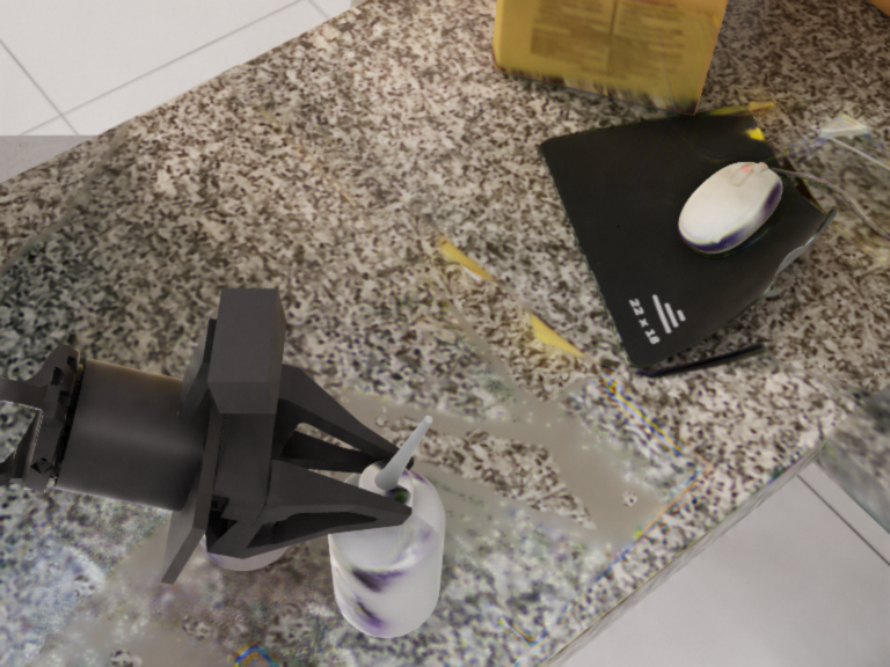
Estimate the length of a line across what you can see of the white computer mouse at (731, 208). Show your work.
Real span ~ 5.1 cm
Endpoints: (704, 181), (754, 232)
Apparent span = sqrt((754 - 704)**2 + (232 - 181)**2) = 71 px
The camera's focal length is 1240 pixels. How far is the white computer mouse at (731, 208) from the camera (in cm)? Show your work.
Depth = focal length * real span / apparent span = 1240 * 5.1 / 71 = 89.1 cm
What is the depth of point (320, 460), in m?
0.58
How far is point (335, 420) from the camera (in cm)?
55.6
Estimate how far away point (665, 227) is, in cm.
89.4
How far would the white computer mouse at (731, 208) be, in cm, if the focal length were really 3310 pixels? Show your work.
Depth = focal length * real span / apparent span = 3310 * 5.1 / 71 = 237.8 cm
